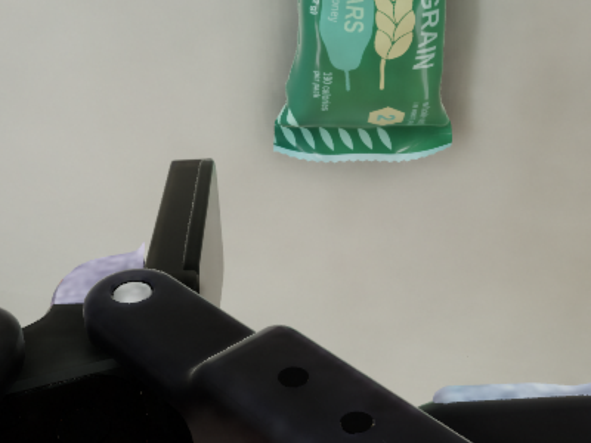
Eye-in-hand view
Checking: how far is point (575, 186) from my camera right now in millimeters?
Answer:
335 mm
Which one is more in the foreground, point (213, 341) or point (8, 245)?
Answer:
Point (213, 341)
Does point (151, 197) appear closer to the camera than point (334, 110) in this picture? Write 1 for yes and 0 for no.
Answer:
0
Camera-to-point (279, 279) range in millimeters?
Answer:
357 mm
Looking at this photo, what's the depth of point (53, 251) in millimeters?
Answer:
339 mm
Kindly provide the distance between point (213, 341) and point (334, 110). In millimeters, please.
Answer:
184 mm
